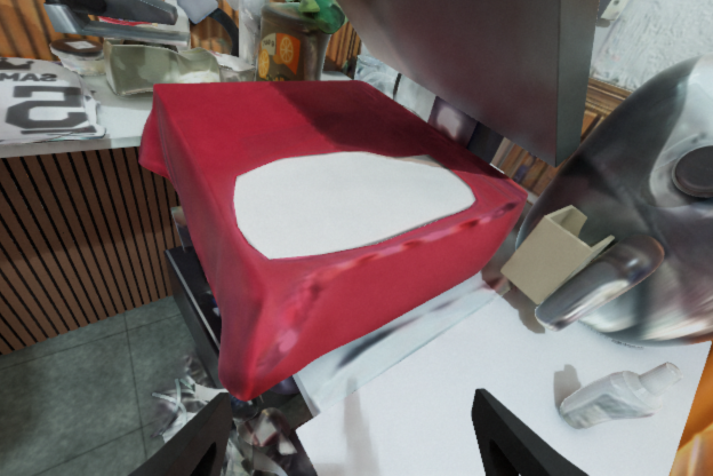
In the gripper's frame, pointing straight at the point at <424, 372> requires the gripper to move down.
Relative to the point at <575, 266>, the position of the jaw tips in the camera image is lower.
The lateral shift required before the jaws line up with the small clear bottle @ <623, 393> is 23.7 cm to the right.
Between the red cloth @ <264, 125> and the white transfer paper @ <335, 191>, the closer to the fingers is the white transfer paper.
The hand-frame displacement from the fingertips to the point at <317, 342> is 2.9 cm to the left, 10.3 cm down and 14.4 cm forward.
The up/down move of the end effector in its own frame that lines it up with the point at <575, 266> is 6.4 cm down.
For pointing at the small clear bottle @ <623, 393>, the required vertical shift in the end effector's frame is down.
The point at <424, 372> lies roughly 24.2 cm from the fingertips.
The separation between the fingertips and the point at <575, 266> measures 32.9 cm.
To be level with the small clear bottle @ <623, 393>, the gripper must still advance 11.8 cm.
